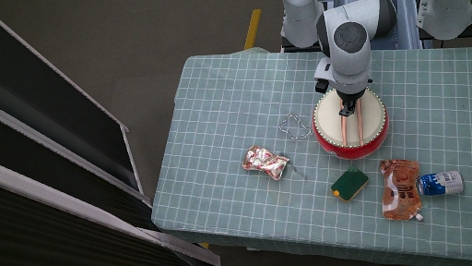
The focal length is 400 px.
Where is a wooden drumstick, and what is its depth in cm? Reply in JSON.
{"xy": [344, 128], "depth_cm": 122.3}
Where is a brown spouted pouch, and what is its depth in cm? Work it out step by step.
Pixel: (406, 199)
Edges: (399, 159), (402, 219)
Size in the image = sqrt((402 - 399)**2 + (219 - 159)**2) = 60 px
Actual size ~ 18.7 cm
Depth = focal length * actual size / size in the image = 400 * 18.7 / 60 = 124.7 cm
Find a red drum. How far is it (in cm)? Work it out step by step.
Pixel: (324, 120)
Edges: (312, 124), (388, 122)
Size in the image = sqrt((388 - 312)**2 + (124 - 122)**2) = 76 px
Actual size ~ 23.2 cm
Depth = focal length * actual size / size in the image = 400 * 23.2 / 76 = 122.1 cm
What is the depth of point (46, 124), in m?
1.573
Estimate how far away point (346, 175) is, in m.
1.281
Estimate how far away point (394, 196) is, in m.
1.229
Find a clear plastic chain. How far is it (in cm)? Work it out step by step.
Pixel: (285, 130)
Edges: (284, 120), (306, 136)
Size in the image = sqrt((306 - 284)**2 + (136 - 120)**2) = 27 px
Actual size ~ 10.0 cm
Depth = focal length * actual size / size in the image = 400 * 10.0 / 27 = 148.1 cm
